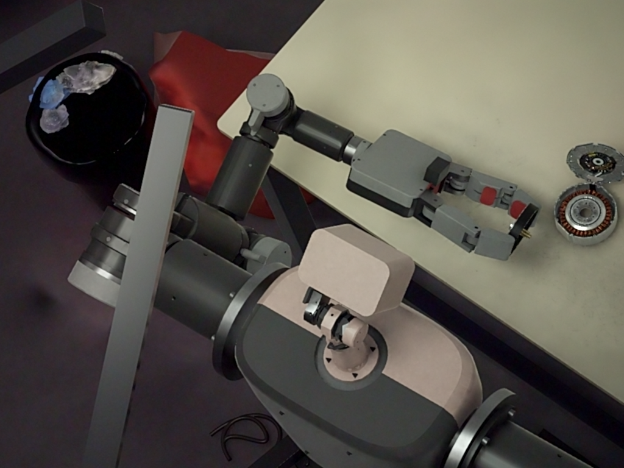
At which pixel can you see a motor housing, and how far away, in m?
(574, 228), 2.887 m

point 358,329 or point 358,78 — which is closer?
point 358,329

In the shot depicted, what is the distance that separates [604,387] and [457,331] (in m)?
0.814

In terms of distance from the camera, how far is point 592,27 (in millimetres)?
3058

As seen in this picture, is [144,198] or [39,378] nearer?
[144,198]

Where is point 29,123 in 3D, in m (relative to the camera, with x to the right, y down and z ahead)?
(-0.566, -0.222, 3.797)

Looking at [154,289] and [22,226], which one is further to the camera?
[22,226]

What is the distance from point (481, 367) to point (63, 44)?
2135 mm

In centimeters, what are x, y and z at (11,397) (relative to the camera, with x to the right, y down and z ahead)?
(-61.2, 33.3, 386.0)

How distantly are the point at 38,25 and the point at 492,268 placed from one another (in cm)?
134.5

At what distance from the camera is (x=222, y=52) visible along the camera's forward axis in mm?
3730

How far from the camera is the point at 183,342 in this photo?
3840mm

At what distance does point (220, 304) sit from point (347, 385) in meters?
0.227

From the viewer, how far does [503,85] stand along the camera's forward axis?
3.044m

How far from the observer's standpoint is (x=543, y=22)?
10.104 ft

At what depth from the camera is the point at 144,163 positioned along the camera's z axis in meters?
3.834

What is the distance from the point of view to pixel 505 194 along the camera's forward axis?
2852 mm

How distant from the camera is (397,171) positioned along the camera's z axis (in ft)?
9.225
